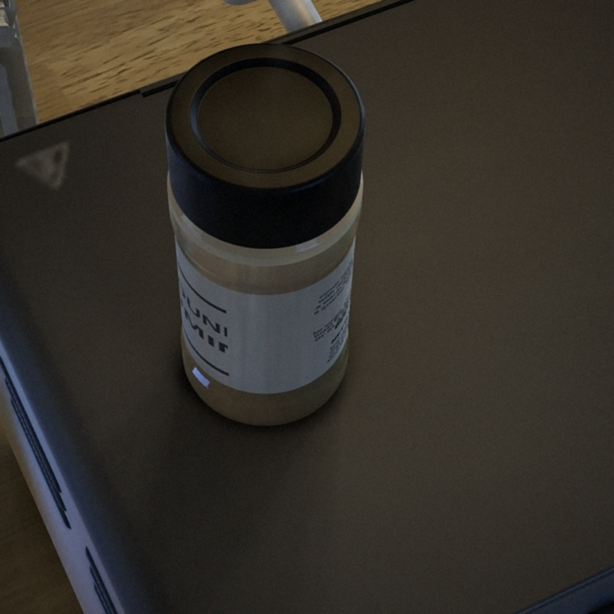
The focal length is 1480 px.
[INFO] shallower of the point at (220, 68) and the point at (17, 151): The point at (220, 68)
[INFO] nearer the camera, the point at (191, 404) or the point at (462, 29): The point at (191, 404)
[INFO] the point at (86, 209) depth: 17 inches
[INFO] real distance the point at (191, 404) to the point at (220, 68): 4 inches
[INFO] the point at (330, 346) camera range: 15 inches
